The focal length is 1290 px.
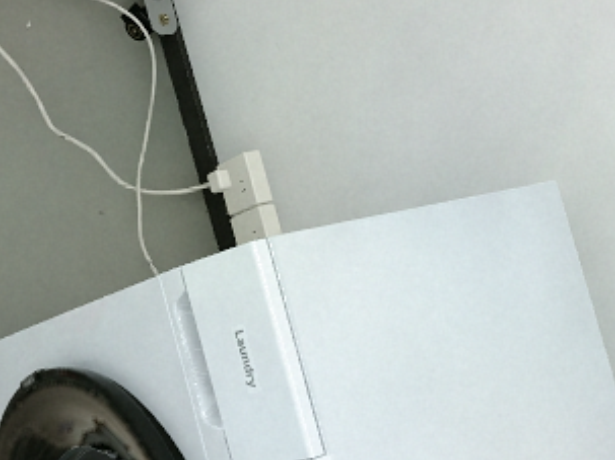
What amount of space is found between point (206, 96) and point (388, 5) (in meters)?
0.46

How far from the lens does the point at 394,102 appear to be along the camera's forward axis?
181.1cm

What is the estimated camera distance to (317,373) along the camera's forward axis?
3.846 ft

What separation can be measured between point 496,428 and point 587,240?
392mm

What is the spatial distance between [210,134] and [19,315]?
0.46 meters

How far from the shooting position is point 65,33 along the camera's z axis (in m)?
2.10

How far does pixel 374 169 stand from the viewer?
1.86m

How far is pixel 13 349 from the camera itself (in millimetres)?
1519

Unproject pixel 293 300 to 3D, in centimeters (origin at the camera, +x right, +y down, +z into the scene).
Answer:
(-1.3, 6.5, 117.5)

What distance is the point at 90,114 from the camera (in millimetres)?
2086

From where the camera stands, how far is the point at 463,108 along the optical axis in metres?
1.72

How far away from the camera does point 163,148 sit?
84.87 inches

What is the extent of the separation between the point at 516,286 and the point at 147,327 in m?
0.38

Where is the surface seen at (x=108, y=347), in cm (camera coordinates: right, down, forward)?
(-20.8, 12.3, 134.1)

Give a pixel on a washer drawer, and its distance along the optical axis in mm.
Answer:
(258, 412), 1179 mm
